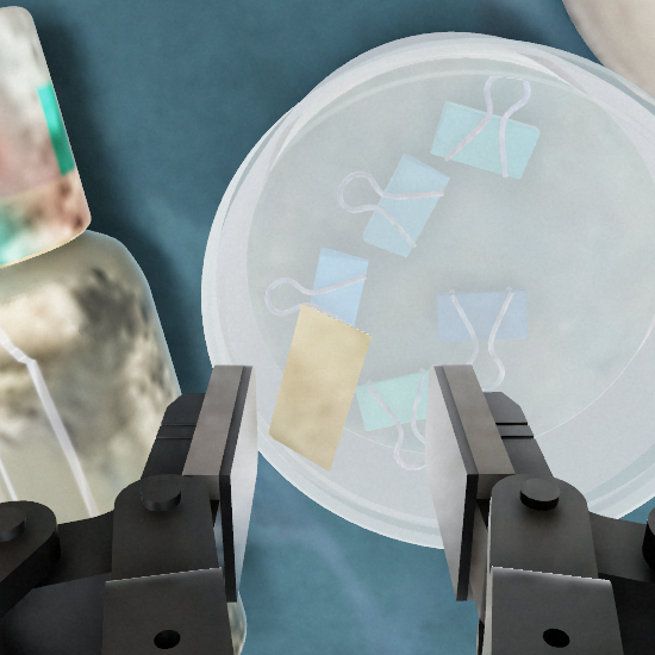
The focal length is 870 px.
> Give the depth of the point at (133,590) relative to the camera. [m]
0.087 meters.
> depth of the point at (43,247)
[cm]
19.4 centimeters.
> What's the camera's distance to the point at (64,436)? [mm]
198 millimeters.
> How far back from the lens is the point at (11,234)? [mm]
189 millimeters.
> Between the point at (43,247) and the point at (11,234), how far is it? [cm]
0.8 centimeters.
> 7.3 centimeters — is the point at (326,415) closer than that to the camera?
No.
